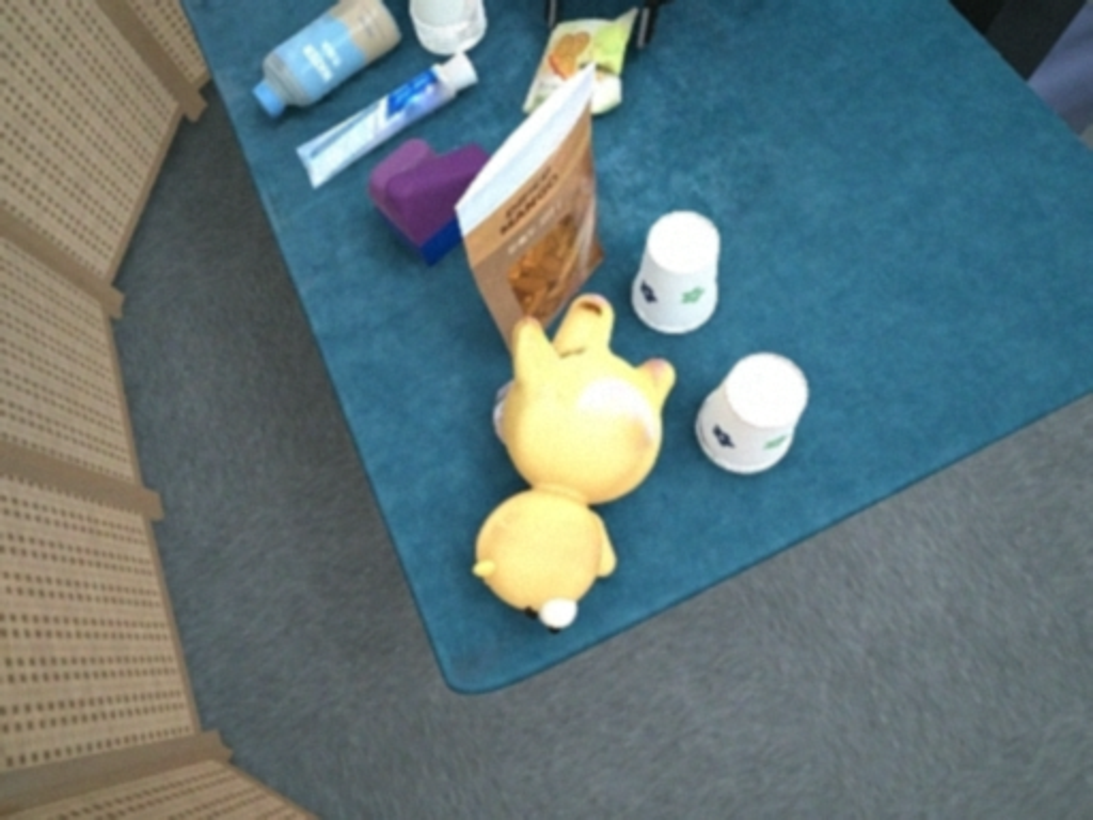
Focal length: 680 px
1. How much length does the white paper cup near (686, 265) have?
approx. 10.6 centimetres
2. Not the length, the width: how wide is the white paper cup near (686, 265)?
approx. 6.0 centimetres
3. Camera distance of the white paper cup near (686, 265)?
approx. 53.0 centimetres
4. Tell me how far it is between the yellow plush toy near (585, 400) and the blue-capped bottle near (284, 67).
approx. 48.6 centimetres
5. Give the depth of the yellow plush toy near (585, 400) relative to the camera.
approx. 47.2 centimetres
